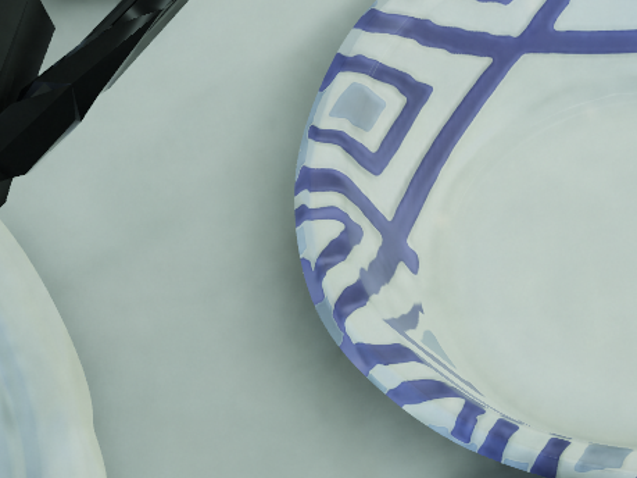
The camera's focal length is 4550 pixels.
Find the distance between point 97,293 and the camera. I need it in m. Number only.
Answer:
0.995
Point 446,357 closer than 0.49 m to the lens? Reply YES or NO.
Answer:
NO
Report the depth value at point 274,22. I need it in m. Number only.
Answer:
1.031
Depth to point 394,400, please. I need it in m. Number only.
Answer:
0.935
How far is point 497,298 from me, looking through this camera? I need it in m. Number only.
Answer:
0.987
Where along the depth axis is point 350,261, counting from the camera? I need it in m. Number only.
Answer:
0.951
